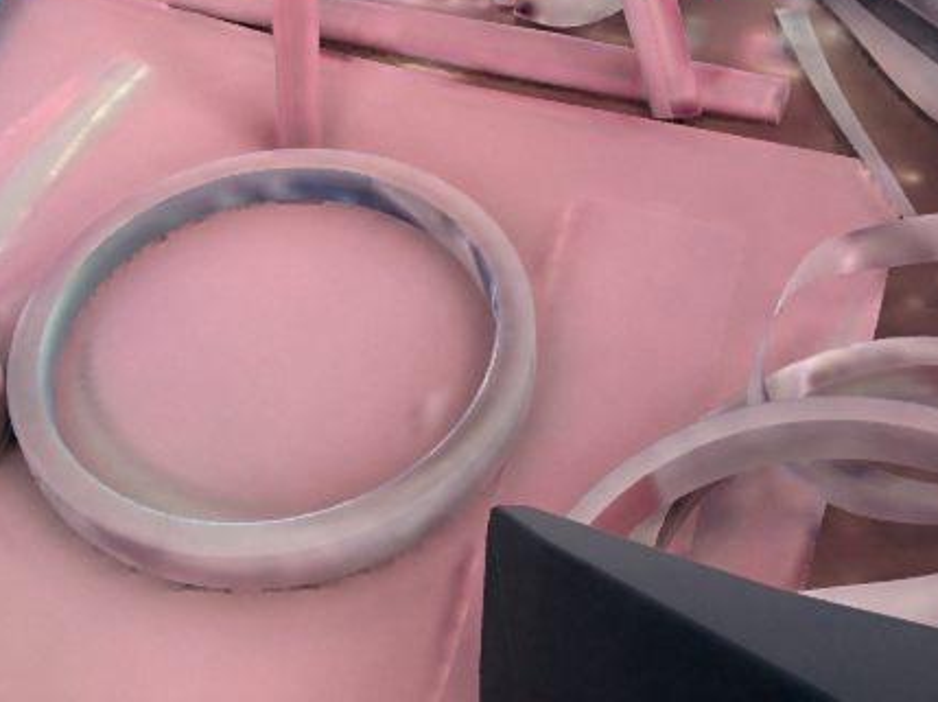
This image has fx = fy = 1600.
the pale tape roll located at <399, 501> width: 8.8 centimetres
